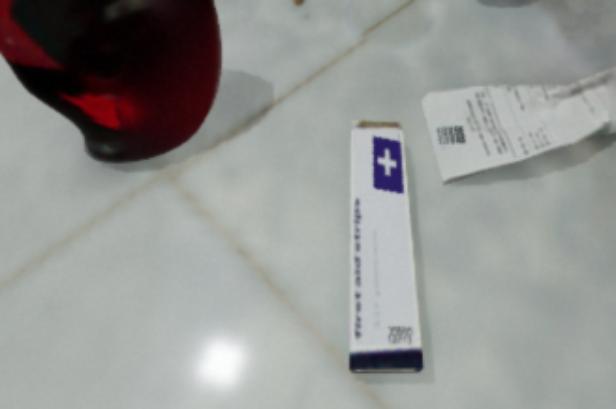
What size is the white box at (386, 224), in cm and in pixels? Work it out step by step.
True size ~ 14.3 cm
Edges: (386, 121), (386, 372)
Size in pixels = 372 - 121 = 251 px
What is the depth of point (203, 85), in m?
0.272
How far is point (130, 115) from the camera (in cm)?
26.1
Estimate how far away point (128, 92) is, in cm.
25.1
